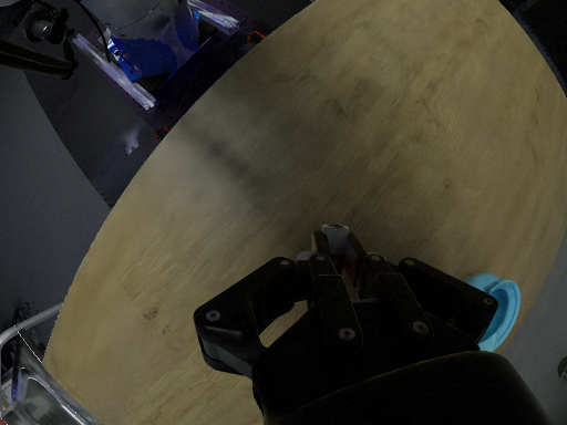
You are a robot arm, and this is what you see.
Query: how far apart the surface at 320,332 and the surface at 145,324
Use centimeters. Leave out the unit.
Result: 28.1
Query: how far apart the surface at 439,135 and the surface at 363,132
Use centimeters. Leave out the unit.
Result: 10.9
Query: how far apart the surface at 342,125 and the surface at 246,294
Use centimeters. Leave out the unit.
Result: 22.7
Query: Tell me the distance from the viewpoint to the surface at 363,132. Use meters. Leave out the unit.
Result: 0.263
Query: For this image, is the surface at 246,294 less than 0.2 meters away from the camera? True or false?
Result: True.
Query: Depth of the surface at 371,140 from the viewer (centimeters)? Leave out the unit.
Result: 26.3
